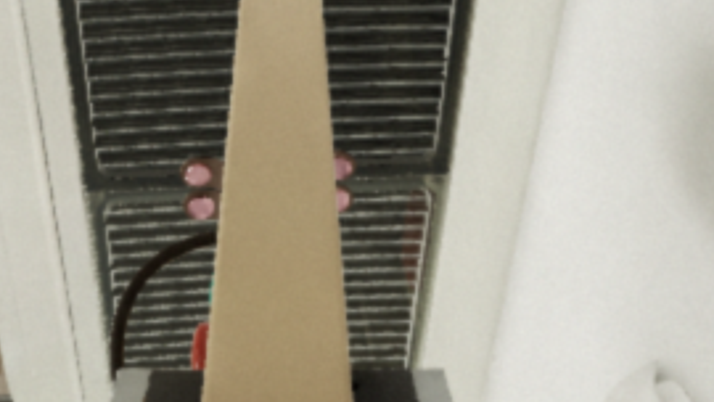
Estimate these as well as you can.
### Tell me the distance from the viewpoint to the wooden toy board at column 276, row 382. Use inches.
6.4 in.

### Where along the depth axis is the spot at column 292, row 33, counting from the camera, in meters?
0.281 m.

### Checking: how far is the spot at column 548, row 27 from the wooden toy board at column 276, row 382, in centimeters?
49.6 cm.

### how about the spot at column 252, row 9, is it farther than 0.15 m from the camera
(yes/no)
Yes.

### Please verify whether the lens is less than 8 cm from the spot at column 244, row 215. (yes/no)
No.

